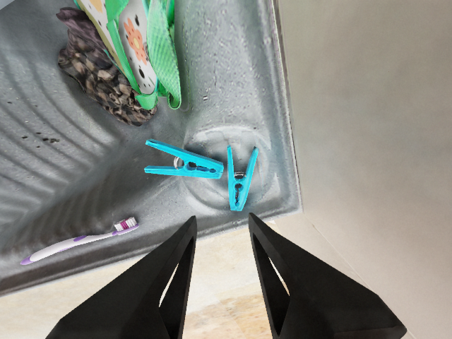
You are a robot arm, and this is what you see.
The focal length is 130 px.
In a straight line, how far is the blue clothes peg at pixel (244, 190) from the fingertips? Reply in plain English.

The distance from the fingertips to the blue clothes peg at pixel (244, 190) is 0.063 m.

In a straight line, how far is the spot at pixel (119, 244) from the fingertips? Reply in plain English.

The distance from the fingertips to the spot at pixel (119, 244) is 0.186 m.

In a straight line, how far is the spot at pixel (63, 98) from the fingertips? Reply in plain English.

The distance from the fingertips to the spot at pixel (63, 98) is 0.362 m.

In a straight line, how far is the spot at pixel (251, 167) from the fingertips? Reply in plain English.

The distance from the fingertips to the spot at pixel (251, 167) is 0.070 m.

